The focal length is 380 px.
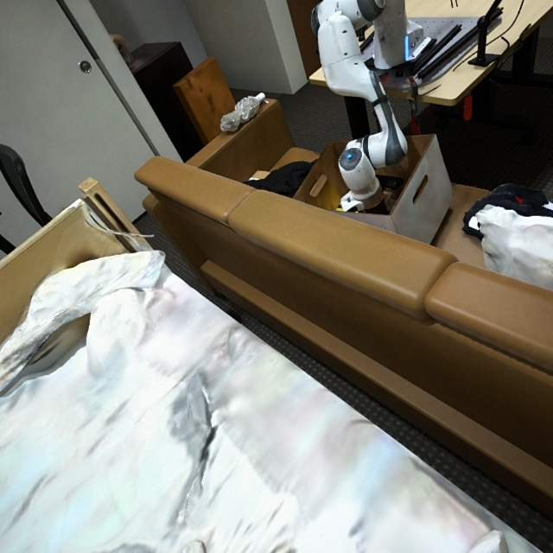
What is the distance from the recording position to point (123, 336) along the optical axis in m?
1.077

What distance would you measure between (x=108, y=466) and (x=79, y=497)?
0.267ft

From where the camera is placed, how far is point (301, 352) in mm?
1695

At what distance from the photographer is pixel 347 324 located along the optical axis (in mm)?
1152

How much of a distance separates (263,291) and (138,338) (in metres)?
0.587

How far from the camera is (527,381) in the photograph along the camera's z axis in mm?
653

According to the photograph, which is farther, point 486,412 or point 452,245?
point 452,245

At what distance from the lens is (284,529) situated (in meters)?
0.684

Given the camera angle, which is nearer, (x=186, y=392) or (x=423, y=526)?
(x=423, y=526)

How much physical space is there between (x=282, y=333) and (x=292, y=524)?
91.9 centimetres

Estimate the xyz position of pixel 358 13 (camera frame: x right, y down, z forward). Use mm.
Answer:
(218, -703, 1021)

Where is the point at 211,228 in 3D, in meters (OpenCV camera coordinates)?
(-0.223, -0.164, 1.309)

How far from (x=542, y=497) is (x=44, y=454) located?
4.035 feet

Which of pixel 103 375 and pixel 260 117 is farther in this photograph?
pixel 260 117

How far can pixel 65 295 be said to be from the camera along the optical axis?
108.0cm

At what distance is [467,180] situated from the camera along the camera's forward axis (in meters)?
2.013

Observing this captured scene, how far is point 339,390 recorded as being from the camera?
5.018 ft

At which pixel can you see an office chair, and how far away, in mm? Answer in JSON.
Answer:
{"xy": [12, 174], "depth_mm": 1766}
